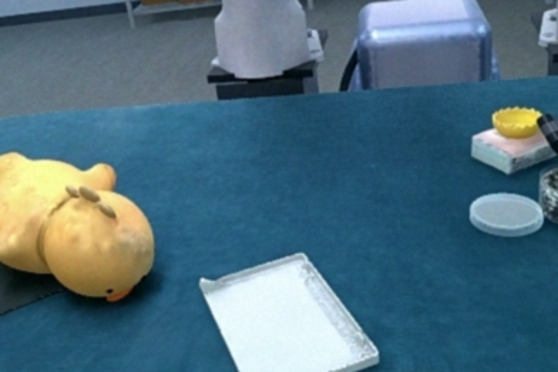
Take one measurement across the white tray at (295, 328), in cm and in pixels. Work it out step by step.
Actual size ≈ 9.8 cm
Opposite edges: (226, 344), (341, 302)
Apparent size = √((341 - 226)² + (344 - 302)²) = 122 px
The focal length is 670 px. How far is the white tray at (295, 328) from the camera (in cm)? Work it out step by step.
Distance = focal length × actual size / apparent size = 670 × 9.8 / 122 = 53.8 cm
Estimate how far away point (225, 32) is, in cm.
107.0
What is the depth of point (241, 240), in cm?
65.6
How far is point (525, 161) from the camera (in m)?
0.683
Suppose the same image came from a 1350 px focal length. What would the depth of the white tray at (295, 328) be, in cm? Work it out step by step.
Distance = focal length × actual size / apparent size = 1350 × 9.8 / 122 = 108.4 cm
